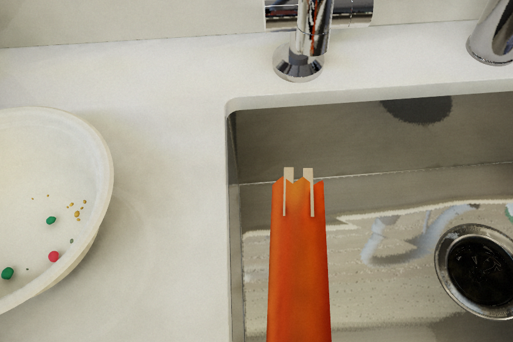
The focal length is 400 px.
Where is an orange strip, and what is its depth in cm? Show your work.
Position in the image: (300, 227)
Endpoints: (267, 315), (330, 315)
Span in the image = 330 - 267 = 63 px
Physical span: about 2.6 cm
Depth = focal length * physical span / span in the image = 400 * 2.6 / 63 = 16.5 cm
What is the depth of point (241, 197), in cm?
50.4
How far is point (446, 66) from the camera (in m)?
0.398
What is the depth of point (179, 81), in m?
0.386
